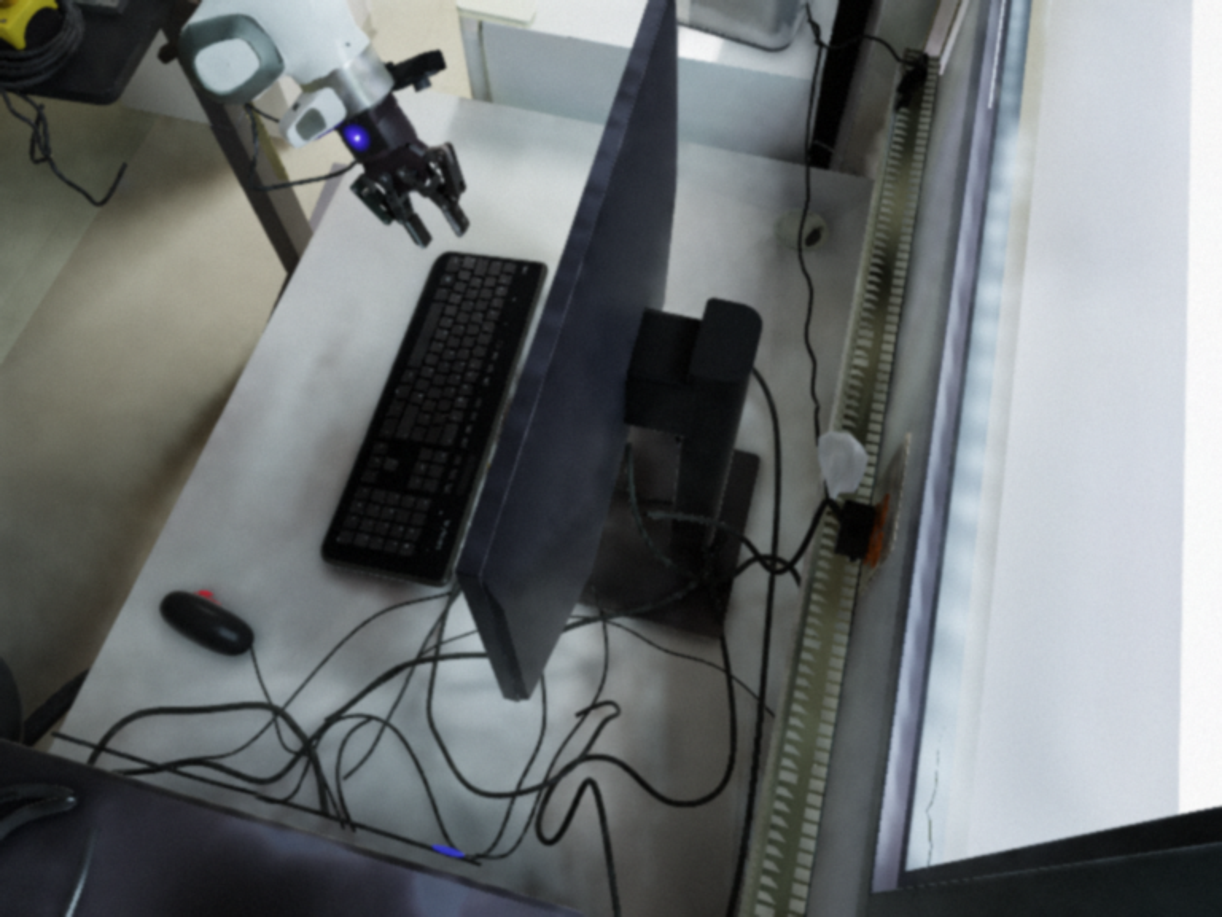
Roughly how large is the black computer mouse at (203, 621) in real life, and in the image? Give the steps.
Actual size ≈ 10.8 cm
Endpoints: (168, 593), (244, 654)
Size in the image = √((244 − 168)² + (654 − 593)²) = 97 px
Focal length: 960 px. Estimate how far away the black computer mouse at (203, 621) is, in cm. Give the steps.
Distance from the camera = focal length × actual size ÷ size in the image = 960 × 10.8 ÷ 97 = 106.9 cm
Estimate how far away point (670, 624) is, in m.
1.068
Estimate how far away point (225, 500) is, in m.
1.158
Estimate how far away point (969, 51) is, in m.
1.062
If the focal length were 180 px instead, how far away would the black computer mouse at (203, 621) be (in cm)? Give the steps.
Distance from the camera = focal length × actual size ÷ size in the image = 180 × 10.8 ÷ 97 = 20.0 cm
